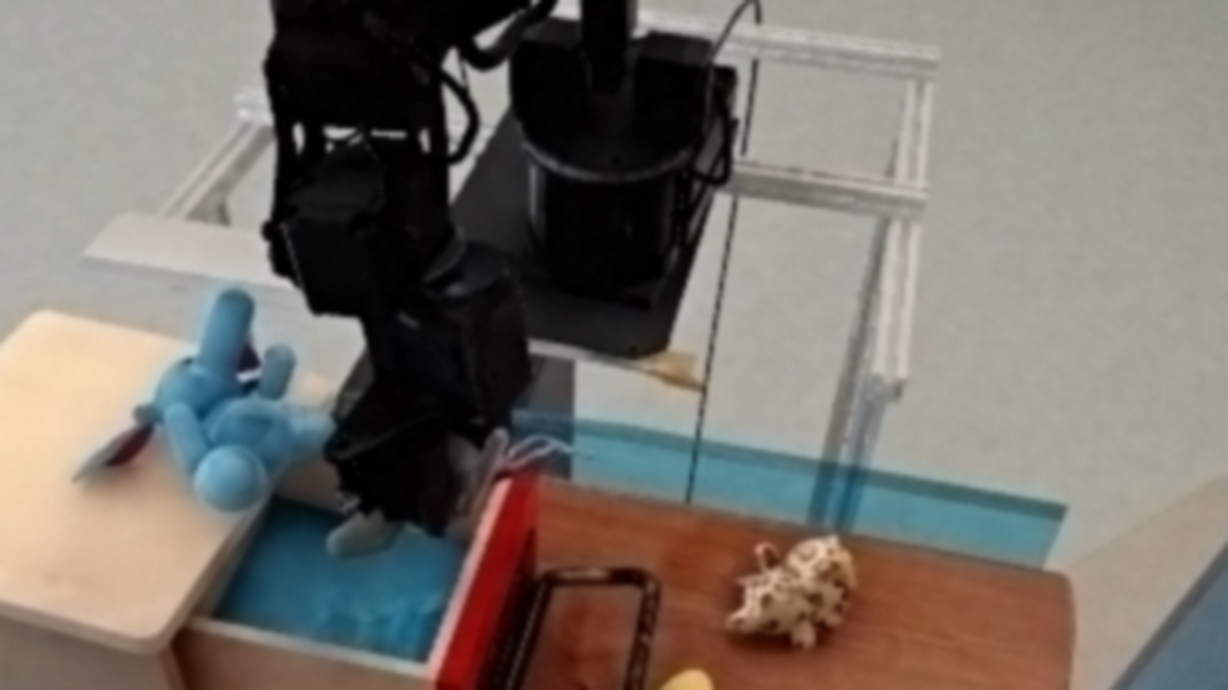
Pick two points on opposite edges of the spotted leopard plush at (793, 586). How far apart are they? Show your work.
Physical size ≈ 4.7 cm
Opposite edges: (749, 576), (851, 601)
Size in pixels = √((851 - 749)² + (601 - 576)²) = 105 px
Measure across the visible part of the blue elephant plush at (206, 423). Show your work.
Physical size ≈ 5.8 cm
Opposite edges: (158, 385), (273, 476)
Size in pixels = √((273 - 158)² + (476 - 385)²) = 147 px
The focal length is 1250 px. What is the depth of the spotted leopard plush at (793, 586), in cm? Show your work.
Depth = focal length · physical size / size in pixels = 1250 · 4.7 / 105 = 56.0 cm
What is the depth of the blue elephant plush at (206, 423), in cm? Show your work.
Depth = focal length · physical size / size in pixels = 1250 · 5.8 / 147 = 49.3 cm
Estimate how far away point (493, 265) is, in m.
0.375
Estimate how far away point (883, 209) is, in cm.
84.8
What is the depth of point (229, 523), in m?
0.475
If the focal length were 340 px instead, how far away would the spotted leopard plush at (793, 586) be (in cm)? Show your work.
Depth = focal length · physical size / size in pixels = 340 · 4.7 / 105 = 15.2 cm
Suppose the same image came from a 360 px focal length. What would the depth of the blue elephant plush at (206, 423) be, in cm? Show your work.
Depth = focal length · physical size / size in pixels = 360 · 5.8 / 147 = 14.2 cm
